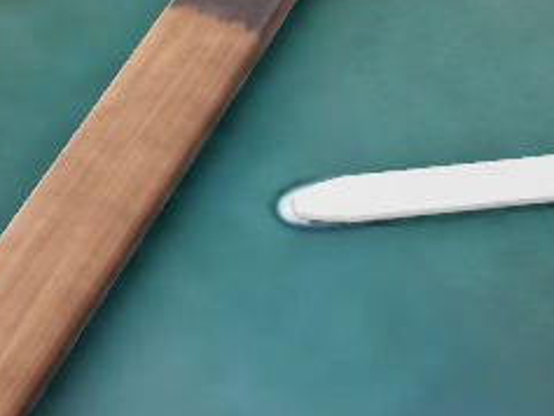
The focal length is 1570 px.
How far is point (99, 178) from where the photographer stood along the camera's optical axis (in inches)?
14.01

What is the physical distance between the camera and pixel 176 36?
0.387m

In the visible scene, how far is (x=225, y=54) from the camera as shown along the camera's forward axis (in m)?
0.384

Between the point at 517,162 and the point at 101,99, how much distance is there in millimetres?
100

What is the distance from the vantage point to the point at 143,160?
1.182 ft

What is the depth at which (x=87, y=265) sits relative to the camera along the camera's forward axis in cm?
34.0

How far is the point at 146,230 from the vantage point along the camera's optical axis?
0.356m

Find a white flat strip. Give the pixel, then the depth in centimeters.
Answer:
(417, 195), 35.7 centimeters

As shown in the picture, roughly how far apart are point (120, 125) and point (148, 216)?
0.026m

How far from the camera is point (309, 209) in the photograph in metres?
0.356

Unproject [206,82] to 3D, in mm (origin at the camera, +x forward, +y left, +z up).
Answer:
(377, 17, 30)

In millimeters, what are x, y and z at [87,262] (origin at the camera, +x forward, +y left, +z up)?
(341, 41, -12)

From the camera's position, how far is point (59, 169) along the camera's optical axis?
358mm

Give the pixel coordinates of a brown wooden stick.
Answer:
[29,316]
